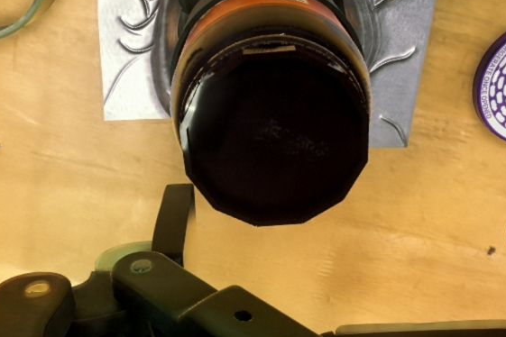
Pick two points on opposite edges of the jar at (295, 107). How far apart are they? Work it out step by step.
Actual span ≈ 6.6 cm
Edge pixels: (169, 107), (371, 107)
Apparent span = 371 - 169 = 202 px
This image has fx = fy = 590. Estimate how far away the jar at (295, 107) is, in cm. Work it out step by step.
Depth = focal length × actual span / apparent span = 590 × 6.6 / 202 = 19.3 cm
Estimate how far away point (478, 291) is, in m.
0.363
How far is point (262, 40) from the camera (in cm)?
17.5
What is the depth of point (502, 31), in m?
0.294
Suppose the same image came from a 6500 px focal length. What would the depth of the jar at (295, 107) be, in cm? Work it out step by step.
Depth = focal length × actual span / apparent span = 6500 × 6.6 / 202 = 212.4 cm
